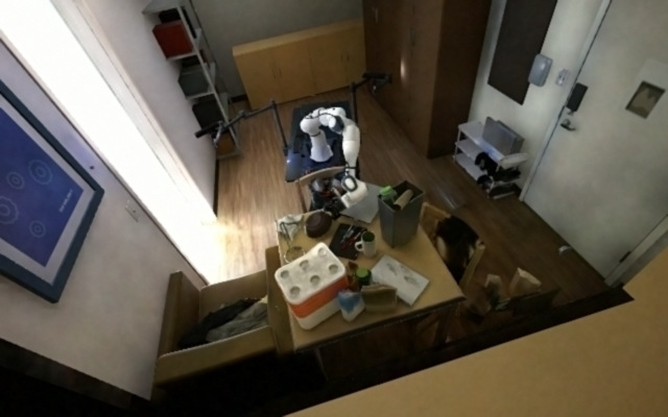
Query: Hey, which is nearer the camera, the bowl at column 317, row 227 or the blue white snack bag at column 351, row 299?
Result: blue white snack bag
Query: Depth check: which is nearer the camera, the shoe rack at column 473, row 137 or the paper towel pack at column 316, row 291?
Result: paper towel pack
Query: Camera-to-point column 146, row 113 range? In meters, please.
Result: 2.4
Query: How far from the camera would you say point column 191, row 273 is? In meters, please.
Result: 2.3
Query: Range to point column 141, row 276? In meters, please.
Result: 1.7
